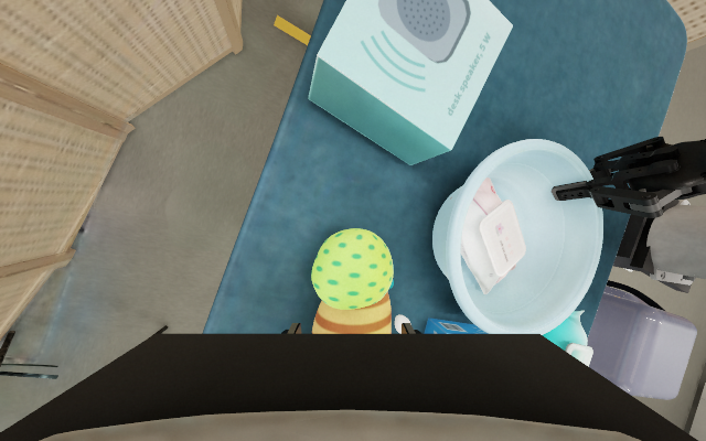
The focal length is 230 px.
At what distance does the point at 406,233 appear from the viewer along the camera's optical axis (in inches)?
13.50

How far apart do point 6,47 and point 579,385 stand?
889 millimetres

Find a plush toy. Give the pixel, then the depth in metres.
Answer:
[337,269], 0.237 metres

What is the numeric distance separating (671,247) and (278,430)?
0.785m

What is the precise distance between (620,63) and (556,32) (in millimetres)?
173

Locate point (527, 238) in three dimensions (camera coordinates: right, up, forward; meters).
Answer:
(0.295, -0.031, 0.384)

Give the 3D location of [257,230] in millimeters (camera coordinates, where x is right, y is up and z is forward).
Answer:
(-120, -13, 286)

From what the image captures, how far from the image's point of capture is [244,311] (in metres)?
0.290

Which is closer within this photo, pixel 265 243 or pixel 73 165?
pixel 265 243

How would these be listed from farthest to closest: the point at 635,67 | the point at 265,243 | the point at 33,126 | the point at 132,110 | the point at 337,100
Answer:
the point at 132,110 > the point at 33,126 > the point at 635,67 > the point at 265,243 > the point at 337,100

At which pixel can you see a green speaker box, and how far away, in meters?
(385,52), 0.218 meters

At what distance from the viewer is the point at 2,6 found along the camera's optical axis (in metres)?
0.395

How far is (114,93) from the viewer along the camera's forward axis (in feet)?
2.213

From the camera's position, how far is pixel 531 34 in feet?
1.224

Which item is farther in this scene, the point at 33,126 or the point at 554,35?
the point at 33,126

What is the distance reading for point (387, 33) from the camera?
217 mm

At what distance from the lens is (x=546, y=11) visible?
377 mm

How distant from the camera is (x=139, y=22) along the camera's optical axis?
22.43 inches

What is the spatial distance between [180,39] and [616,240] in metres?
1.240
